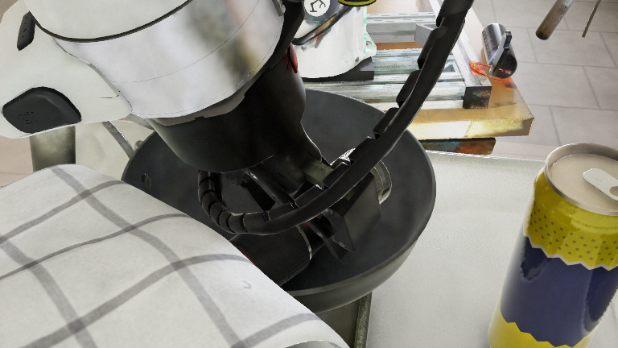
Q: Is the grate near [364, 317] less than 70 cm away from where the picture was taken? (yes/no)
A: yes
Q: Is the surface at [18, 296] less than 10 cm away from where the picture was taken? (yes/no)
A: no
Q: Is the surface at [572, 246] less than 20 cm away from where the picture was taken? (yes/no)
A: no
